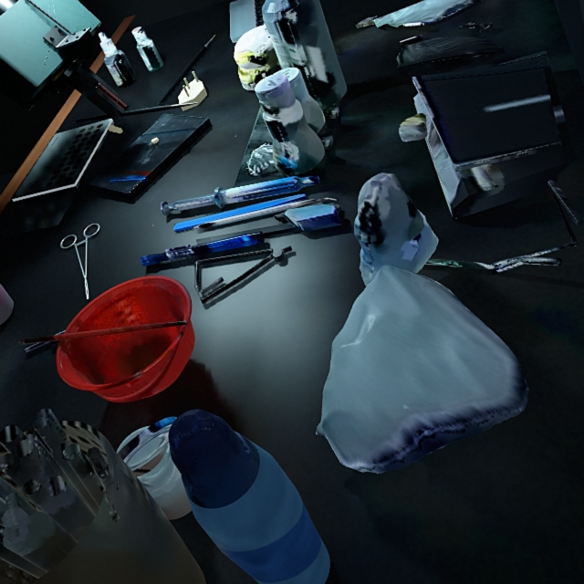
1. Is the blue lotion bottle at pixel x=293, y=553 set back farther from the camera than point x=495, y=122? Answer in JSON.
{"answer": false}
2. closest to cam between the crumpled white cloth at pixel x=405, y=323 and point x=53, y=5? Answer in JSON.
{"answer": "crumpled white cloth at pixel x=405, y=323"}
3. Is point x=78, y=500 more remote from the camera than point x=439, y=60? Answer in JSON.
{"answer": false}
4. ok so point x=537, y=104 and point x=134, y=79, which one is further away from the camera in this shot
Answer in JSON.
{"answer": "point x=134, y=79"}
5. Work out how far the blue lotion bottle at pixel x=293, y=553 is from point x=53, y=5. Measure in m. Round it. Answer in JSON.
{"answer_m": 0.67}
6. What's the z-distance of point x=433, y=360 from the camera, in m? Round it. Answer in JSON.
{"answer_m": 0.40}
